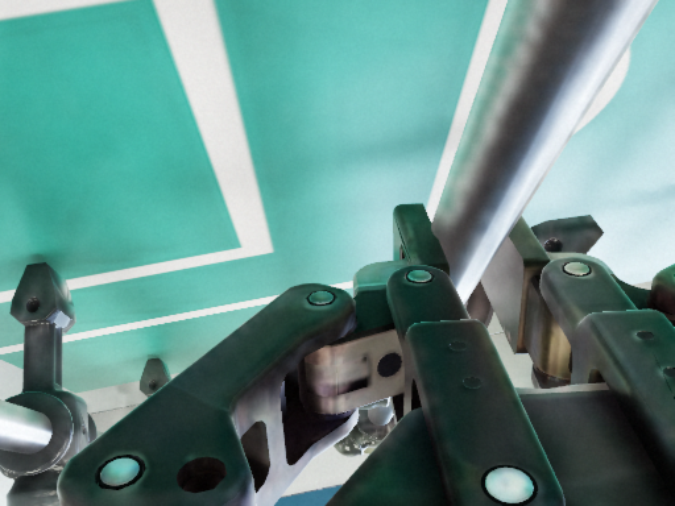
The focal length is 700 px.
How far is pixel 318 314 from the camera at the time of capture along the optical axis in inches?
4.63

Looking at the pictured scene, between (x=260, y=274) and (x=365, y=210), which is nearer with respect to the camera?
(x=365, y=210)

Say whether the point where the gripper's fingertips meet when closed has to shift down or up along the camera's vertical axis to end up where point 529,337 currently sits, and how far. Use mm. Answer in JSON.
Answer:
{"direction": "down", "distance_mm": 21}

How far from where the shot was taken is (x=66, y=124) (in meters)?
0.216

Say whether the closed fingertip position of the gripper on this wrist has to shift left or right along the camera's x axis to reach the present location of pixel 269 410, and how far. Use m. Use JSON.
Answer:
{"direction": "left", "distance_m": 0.038}

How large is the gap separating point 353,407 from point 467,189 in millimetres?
44

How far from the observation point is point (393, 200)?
12.69 inches

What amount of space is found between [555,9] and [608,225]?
0.376 metres

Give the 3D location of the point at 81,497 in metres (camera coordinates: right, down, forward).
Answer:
(-0.030, 0.029, 0.082)

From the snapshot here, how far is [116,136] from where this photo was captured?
22.7 cm

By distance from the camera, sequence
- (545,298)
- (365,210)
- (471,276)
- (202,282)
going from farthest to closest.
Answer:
(202,282) → (365,210) → (471,276) → (545,298)

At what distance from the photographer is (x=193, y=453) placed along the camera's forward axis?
88mm

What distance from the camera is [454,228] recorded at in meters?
0.137

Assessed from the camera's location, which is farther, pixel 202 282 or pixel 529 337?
pixel 202 282

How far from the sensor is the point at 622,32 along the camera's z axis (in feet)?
0.254

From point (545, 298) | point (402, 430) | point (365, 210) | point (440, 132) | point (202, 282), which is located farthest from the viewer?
point (202, 282)

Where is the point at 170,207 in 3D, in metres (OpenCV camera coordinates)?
(-0.067, -0.018, 0.283)

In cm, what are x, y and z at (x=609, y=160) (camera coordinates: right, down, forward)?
(12.7, -4.4, 32.8)

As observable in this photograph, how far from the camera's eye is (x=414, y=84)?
0.234 m

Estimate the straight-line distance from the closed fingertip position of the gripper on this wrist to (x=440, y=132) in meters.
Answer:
0.105

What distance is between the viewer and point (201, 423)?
9.3 centimetres

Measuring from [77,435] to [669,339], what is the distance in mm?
241

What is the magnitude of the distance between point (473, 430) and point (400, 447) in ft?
0.040

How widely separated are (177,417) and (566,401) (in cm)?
5.4

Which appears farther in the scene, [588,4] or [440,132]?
[440,132]

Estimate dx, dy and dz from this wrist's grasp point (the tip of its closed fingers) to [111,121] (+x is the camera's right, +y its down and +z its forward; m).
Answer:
(-0.099, -0.037, 0.045)

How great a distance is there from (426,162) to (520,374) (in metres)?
0.329
